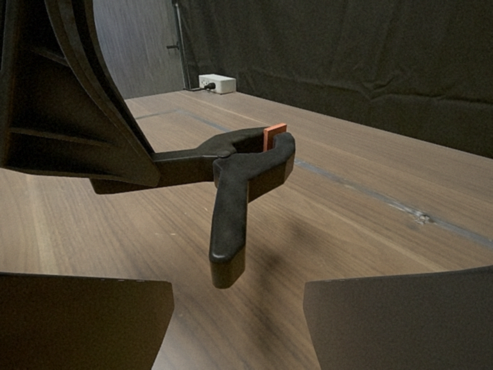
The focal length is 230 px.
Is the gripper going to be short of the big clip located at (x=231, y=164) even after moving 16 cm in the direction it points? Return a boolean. false
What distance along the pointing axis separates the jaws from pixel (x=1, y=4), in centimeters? Looks like 4.0 cm.
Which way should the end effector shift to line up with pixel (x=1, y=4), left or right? I'm going with left.
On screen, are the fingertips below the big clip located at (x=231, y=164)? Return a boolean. True.
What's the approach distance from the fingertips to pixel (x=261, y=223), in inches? Pixel (x=261, y=223): 7.1 in.
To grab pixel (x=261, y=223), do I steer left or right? Right, that's it.
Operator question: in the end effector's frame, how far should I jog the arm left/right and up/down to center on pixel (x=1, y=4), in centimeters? In gripper coordinates, pointing the fingers straight at pixel (x=1, y=4) calls for a shift of 9.0 cm left and 10.0 cm up.
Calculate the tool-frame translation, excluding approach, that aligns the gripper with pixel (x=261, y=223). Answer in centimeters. The sideways and vertical offset from the gripper's axis to pixel (x=261, y=223) is 2.1 cm right and 6.9 cm down.
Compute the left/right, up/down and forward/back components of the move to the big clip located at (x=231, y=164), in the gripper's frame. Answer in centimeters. Shift 0.7 cm left, 2.5 cm up and 8.9 cm forward.
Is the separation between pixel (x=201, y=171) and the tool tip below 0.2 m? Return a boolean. true
